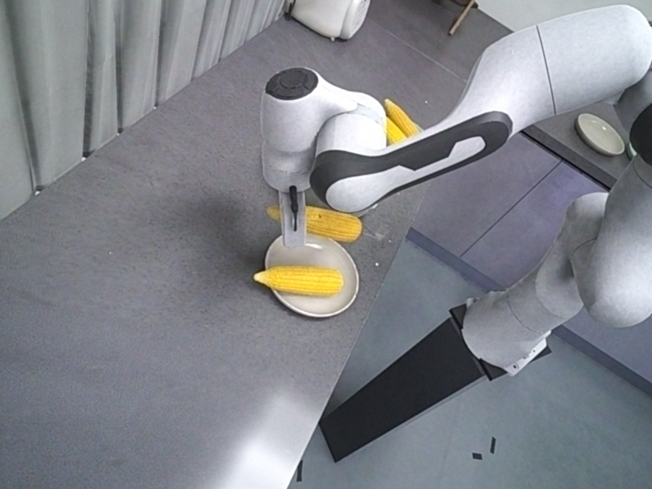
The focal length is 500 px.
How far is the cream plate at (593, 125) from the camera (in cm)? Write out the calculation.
Actual span: about 19.4 cm
Opposite edges: (579, 115), (618, 154)
Apparent span = sqrt((618 - 579)^2 + (154 - 115)^2) = 55 px
Distance = focal length * actual span / apparent span = 500 * 19.4 / 55 = 176.4 cm
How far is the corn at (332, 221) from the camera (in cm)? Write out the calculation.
Actual span: about 5.0 cm
Opposite edges: (329, 238), (334, 211)
Apparent span = sqrt((334 - 329)^2 + (238 - 211)^2) = 27 px
Distance = focal length * actual span / apparent span = 500 * 5.0 / 27 = 92.6 cm
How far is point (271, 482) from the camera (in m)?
0.78
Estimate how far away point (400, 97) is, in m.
1.52
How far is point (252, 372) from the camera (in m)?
0.87
